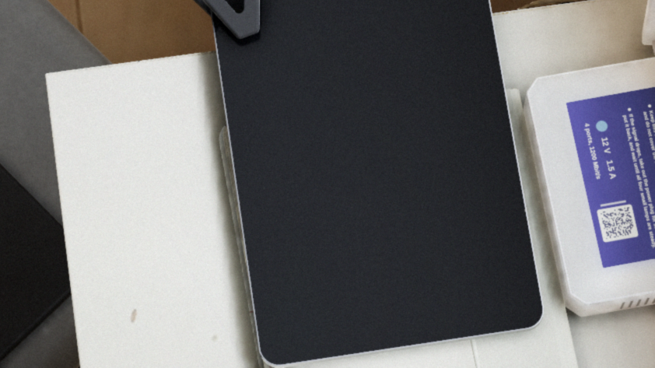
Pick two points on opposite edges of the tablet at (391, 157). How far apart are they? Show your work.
Physical size ≈ 18.0 cm
Edges: (234, 181), (514, 140)
Apparent size = √((514 − 234)² + (181 − 140)²) = 283 px
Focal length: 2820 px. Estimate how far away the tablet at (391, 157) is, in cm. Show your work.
Distance = focal length × physical size / apparent size = 2820 × 18.0 / 283 = 179.4 cm
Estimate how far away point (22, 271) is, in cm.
238.9
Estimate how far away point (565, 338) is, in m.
1.760
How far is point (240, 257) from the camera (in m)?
1.791
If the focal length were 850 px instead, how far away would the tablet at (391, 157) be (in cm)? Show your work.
Distance = focal length × physical size / apparent size = 850 × 18.0 / 283 = 54.1 cm
